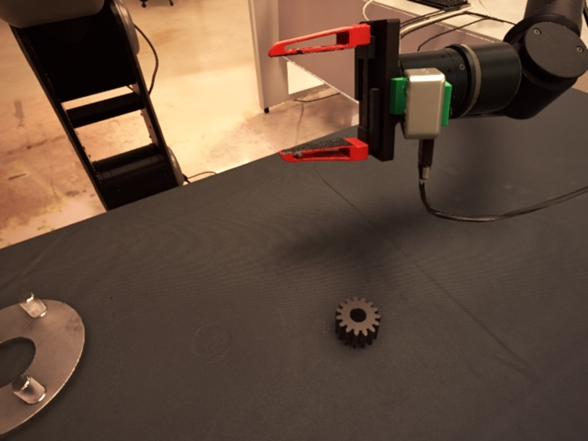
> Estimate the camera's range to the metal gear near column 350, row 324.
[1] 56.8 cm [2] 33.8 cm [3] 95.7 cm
[2] 33.8 cm
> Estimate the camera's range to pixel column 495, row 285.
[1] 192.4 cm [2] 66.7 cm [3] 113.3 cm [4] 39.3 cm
[4] 39.3 cm
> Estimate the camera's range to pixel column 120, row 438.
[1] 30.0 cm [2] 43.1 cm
[1] 30.0 cm
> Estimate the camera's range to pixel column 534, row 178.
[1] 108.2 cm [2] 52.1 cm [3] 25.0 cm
[2] 52.1 cm
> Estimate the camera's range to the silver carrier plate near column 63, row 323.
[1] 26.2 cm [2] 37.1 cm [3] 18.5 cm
[2] 37.1 cm
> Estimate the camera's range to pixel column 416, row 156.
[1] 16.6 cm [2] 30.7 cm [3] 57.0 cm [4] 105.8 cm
[3] 57.0 cm
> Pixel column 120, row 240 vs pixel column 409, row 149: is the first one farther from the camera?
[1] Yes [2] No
[2] No
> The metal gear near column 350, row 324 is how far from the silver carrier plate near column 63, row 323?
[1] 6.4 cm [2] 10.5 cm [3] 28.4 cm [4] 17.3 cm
[3] 28.4 cm
